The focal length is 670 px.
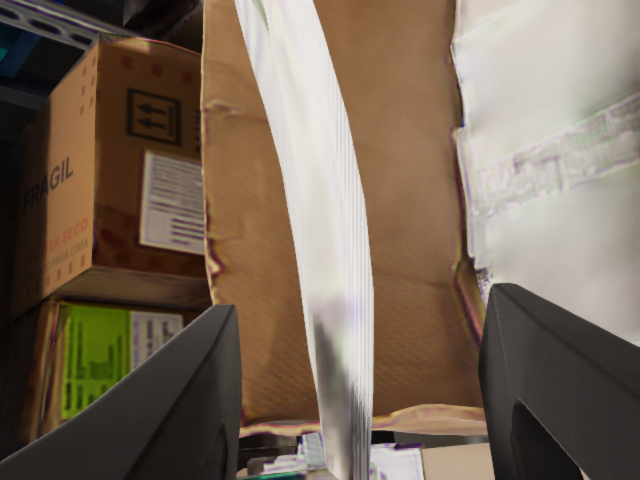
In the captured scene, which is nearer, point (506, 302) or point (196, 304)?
point (506, 302)

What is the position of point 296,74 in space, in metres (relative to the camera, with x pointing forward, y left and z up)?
(0.088, 0.003, 0.022)

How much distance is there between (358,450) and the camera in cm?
7.0

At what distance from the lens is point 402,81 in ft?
1.874

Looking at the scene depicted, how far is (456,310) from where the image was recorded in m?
0.524

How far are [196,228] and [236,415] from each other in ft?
1.805

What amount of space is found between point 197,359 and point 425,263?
1.579 ft

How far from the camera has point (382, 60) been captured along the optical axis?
0.561 m

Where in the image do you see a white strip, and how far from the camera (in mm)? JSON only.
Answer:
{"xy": [316, 203], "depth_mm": 88}

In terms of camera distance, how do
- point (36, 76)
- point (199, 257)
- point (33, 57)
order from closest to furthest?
point (199, 257) < point (36, 76) < point (33, 57)

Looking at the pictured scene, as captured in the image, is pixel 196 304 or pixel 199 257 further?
pixel 196 304

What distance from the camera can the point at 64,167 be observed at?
0.635 meters

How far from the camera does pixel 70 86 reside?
0.656 metres

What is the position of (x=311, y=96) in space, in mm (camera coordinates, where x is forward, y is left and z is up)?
(83, 1, 18)

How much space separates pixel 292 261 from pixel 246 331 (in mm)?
69

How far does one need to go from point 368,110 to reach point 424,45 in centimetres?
10.6

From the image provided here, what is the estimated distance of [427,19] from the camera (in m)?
0.607

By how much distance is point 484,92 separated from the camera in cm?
58.1
